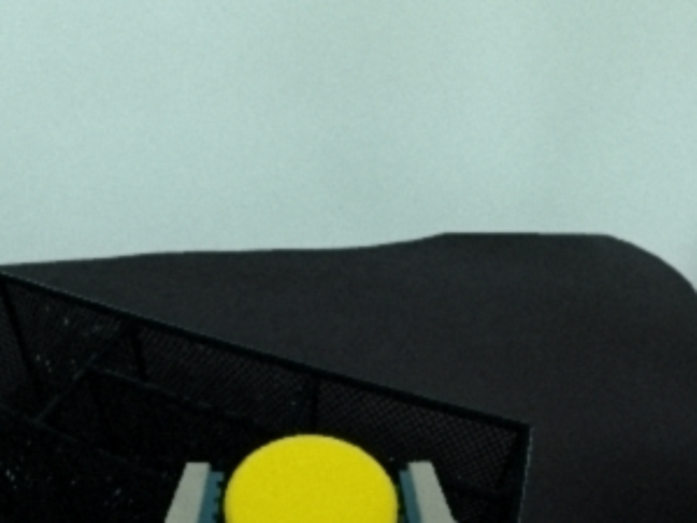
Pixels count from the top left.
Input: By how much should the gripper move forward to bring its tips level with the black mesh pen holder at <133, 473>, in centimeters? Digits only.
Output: 4.4
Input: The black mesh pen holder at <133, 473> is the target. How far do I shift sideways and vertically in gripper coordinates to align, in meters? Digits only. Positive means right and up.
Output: [-0.050, -0.029]
